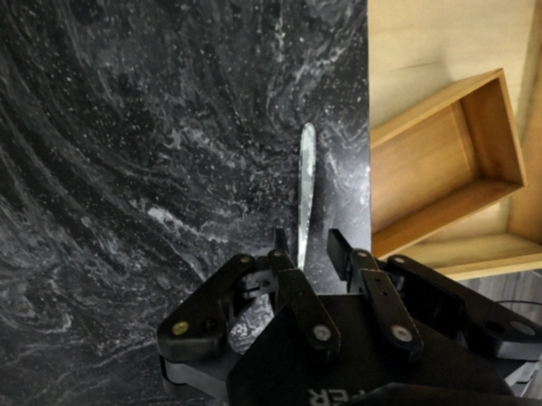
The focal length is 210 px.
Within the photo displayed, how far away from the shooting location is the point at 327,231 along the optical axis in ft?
0.595

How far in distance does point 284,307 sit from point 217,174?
11.1cm

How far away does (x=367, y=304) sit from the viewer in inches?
3.39

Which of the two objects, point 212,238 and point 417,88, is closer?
point 212,238

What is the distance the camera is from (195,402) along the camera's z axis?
24.1 cm

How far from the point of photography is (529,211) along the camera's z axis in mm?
318

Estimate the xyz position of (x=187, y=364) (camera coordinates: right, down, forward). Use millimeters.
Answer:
(-27, 53, 70)

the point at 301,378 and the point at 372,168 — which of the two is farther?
the point at 372,168

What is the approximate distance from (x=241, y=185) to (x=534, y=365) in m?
0.163

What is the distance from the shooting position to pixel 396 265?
0.114 m

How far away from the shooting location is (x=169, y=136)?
0.510 ft

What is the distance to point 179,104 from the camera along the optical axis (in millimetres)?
149

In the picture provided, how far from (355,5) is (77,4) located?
17.3cm

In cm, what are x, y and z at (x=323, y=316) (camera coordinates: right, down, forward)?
(1.8, 3.9, 7.3)

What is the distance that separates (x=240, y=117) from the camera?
15.3 centimetres

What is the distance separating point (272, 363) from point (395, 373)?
36 mm

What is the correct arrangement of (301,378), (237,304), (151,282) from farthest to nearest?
(151,282)
(237,304)
(301,378)
